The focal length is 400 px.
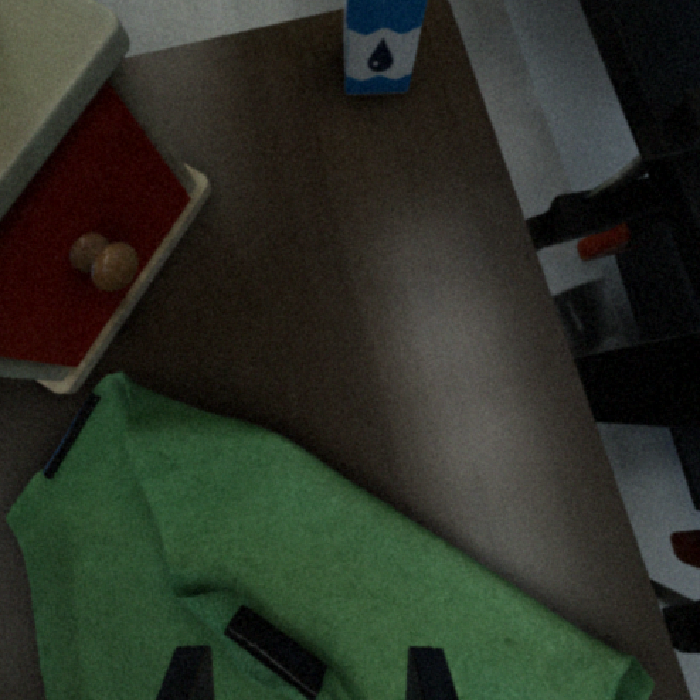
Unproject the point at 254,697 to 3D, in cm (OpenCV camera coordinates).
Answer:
(-4.8, 16.8, 20.0)

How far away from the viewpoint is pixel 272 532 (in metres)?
0.204

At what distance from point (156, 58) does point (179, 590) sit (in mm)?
315

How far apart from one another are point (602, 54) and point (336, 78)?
0.162m

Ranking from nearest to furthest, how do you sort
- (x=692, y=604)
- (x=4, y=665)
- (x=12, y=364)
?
(x=12, y=364), (x=4, y=665), (x=692, y=604)

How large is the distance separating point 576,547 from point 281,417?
164 mm

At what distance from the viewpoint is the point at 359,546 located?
0.667 ft

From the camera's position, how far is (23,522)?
0.643 feet

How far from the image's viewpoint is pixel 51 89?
12.0cm

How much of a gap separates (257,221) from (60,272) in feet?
0.352

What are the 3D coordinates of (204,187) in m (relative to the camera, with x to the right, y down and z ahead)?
(-0.086, -0.096, 0.224)

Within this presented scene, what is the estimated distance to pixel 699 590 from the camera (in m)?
0.920

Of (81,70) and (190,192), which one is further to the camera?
(190,192)

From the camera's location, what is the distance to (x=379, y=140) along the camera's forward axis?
0.796 ft

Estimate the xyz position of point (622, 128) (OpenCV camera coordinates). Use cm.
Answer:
(69.0, -57.5, 106.1)

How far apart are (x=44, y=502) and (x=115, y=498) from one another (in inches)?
1.30

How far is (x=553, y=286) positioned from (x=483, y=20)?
0.763 metres

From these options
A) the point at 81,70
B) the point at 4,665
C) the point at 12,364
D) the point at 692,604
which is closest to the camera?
the point at 81,70

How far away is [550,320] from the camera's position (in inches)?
9.13

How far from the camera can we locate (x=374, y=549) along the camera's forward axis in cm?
20.3

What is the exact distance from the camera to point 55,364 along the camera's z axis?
7.78 inches

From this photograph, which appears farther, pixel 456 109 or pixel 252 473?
pixel 456 109

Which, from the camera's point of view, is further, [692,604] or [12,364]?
[692,604]
